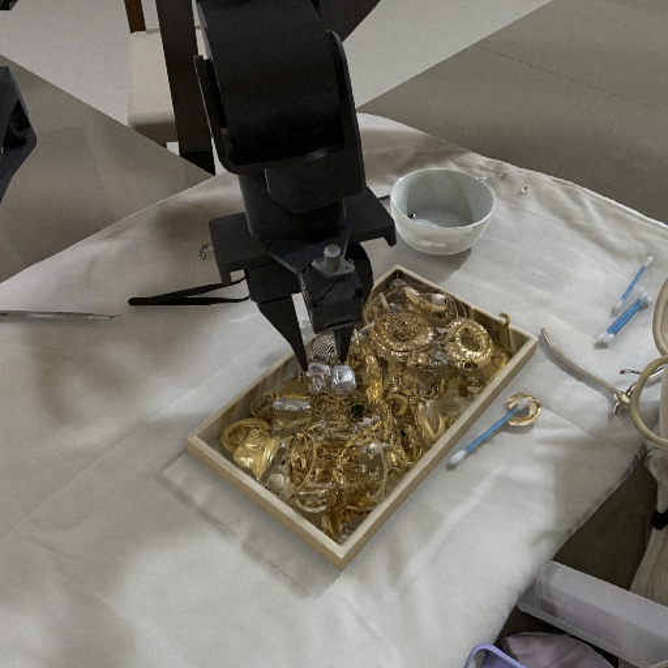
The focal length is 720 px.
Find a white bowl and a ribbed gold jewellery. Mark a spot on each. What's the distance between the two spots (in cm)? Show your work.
White bowl: pixel (466, 208), depth ≈ 62.7 cm
Ribbed gold jewellery: pixel (482, 355), depth ≈ 50.1 cm
Difference in the image plane ≈ 12.5 cm
Depth difference = 62.7 − 50.1 = 12.6 cm
Distance = √(difference in the image plane² + depth difference²) = √(12.5² + 12.6²) = 17.7 cm
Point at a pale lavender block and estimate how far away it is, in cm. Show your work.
Position in the image: (641, 621)
Edges: (587, 641), (614, 585)
Apparent size = √((614 − 587)² + (641 − 585)²) = 62 px
Real size ≈ 3.3 cm
Depth = focal length × real size / apparent size = 720 × 3.3 / 62 = 38.3 cm
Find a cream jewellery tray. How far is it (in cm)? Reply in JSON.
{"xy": [285, 371], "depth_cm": 49.3}
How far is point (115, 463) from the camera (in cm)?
45.1
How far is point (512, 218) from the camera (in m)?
0.637
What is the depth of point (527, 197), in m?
0.655
